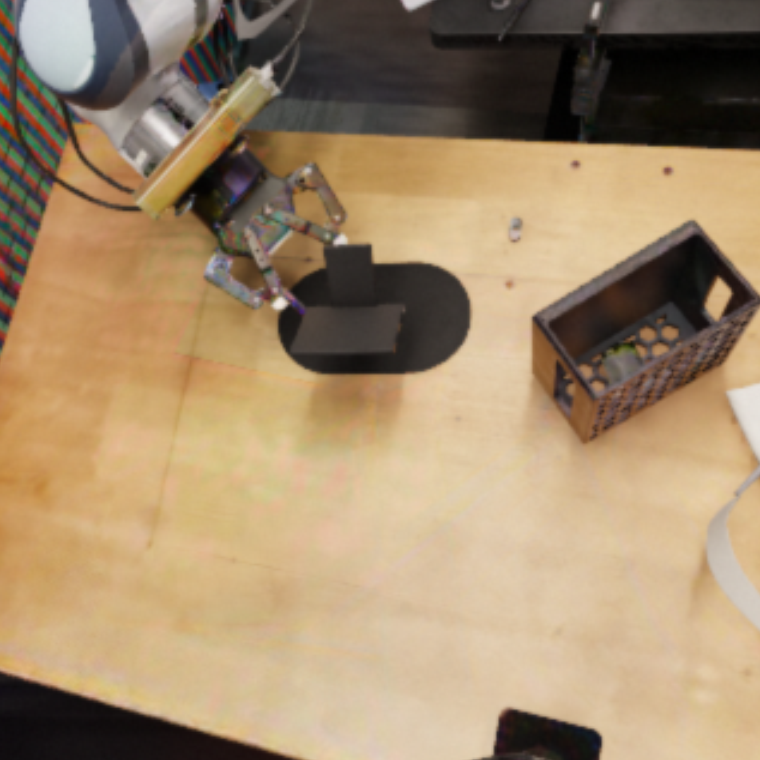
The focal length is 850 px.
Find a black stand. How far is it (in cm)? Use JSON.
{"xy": [391, 324], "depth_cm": 68.4}
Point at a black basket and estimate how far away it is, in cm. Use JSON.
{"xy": [679, 276], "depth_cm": 68.3}
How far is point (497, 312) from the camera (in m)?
0.779
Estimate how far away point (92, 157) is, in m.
0.960
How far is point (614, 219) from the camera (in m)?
0.771
